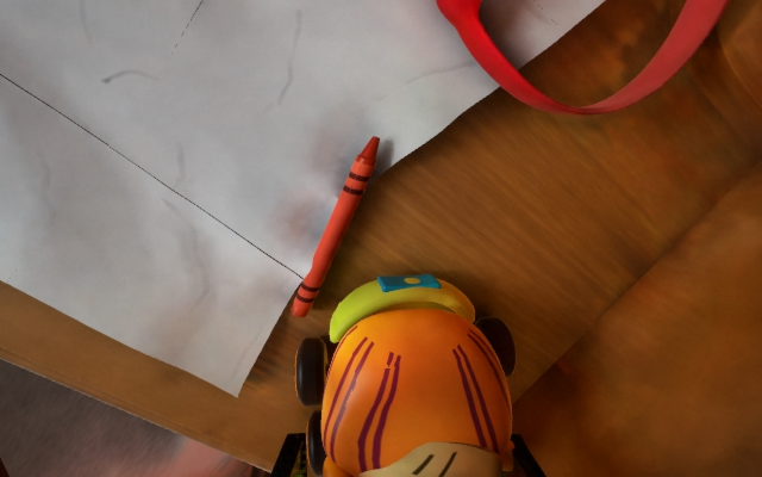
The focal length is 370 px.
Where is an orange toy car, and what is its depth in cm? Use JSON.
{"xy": [419, 414], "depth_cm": 12.5}
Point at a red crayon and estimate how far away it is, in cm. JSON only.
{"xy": [362, 174], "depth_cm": 14.2}
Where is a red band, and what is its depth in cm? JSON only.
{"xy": [462, 11], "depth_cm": 11.2}
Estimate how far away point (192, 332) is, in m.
0.160
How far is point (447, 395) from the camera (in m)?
0.126
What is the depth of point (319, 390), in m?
0.152
